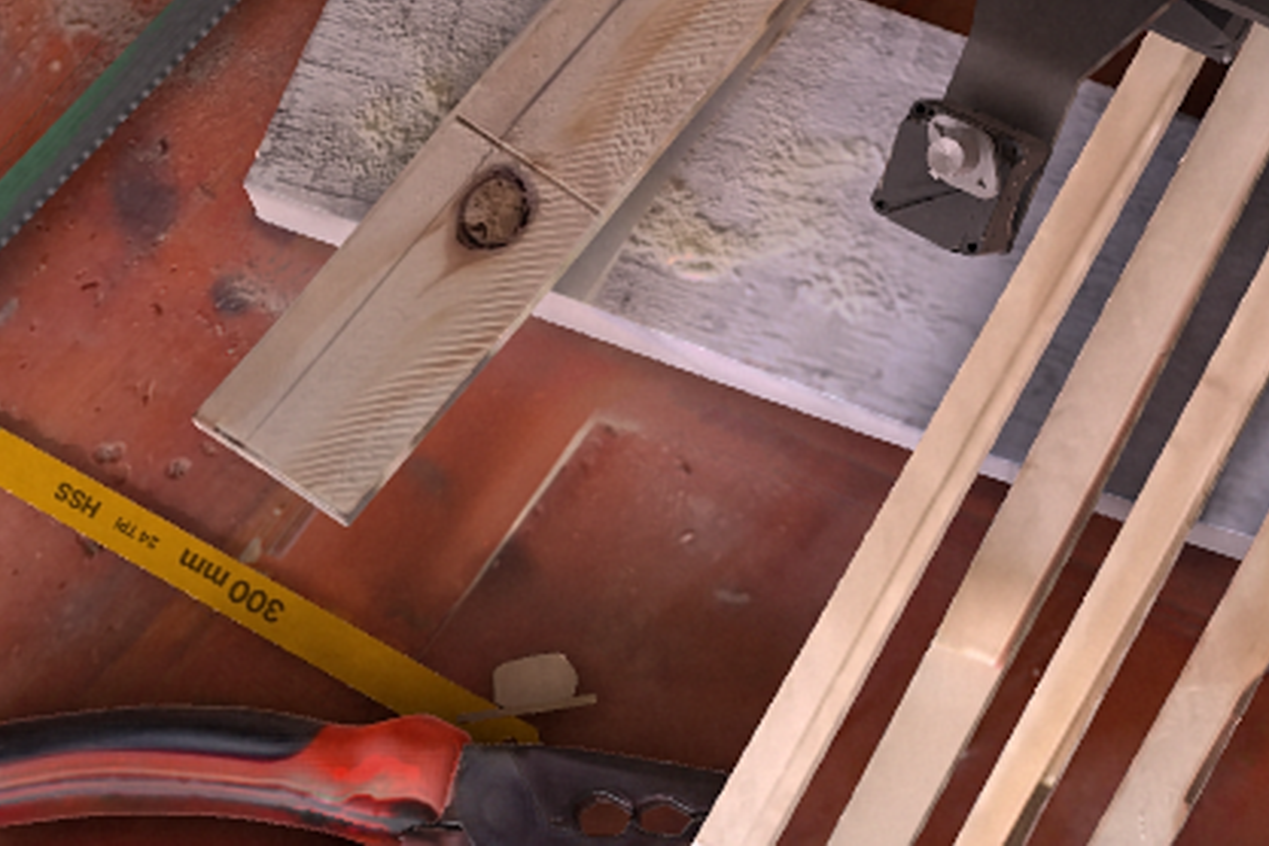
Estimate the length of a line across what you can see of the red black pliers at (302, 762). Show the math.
Real span ≈ 2.5 cm
Endpoints: (301, 827), (304, 718)
Span in the image = √((304 − 301)² + (827 − 718)²) = 109 px
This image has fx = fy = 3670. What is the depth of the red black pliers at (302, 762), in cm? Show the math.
Distance from the camera = focal length × real span / span in the image = 3670 × 2.5 / 109 = 84.2 cm
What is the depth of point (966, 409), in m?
0.83
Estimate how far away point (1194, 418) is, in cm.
83.4
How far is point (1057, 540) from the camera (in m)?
0.83
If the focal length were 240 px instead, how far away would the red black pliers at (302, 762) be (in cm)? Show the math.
Distance from the camera = focal length × real span / span in the image = 240 × 2.5 / 109 = 5.5 cm
